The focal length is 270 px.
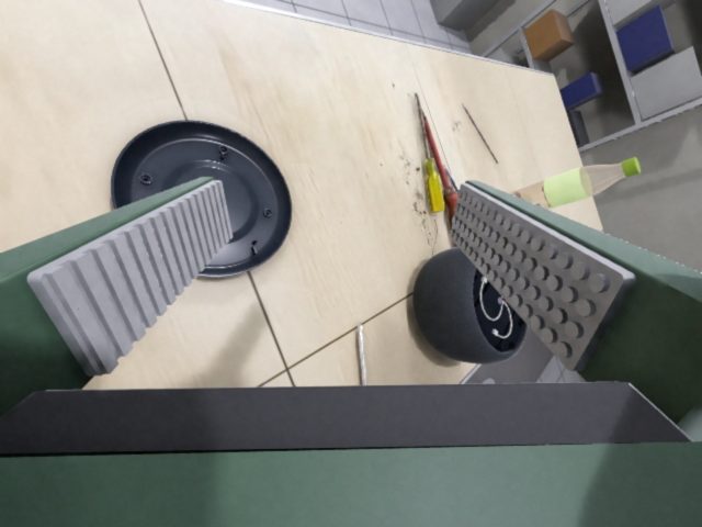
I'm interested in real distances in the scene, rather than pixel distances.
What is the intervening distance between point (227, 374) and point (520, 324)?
36.8 cm

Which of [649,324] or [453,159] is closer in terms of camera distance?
[649,324]

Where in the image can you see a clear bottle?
[587,187]

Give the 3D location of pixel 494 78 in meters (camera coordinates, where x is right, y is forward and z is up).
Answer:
(0.355, 0.681, 0.458)

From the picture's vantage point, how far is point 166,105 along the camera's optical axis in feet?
0.857

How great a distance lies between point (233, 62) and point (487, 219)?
352 millimetres

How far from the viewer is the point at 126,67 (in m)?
0.248

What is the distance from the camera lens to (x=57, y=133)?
0.215 m

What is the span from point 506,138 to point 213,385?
0.770 m

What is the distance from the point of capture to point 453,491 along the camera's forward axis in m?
0.017

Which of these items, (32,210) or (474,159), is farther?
(474,159)

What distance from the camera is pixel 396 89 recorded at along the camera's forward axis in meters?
0.459

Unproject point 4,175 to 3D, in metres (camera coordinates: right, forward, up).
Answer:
(-0.247, 0.196, 0.063)

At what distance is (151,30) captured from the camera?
0.265 m

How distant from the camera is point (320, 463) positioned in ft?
0.059

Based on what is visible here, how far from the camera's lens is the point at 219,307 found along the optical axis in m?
0.259

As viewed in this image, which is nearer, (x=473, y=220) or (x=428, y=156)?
(x=473, y=220)

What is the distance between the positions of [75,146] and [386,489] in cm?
32.0

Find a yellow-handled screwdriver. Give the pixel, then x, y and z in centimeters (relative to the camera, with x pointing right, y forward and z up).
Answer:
(433, 186), at (13.4, 44.4, 12.5)
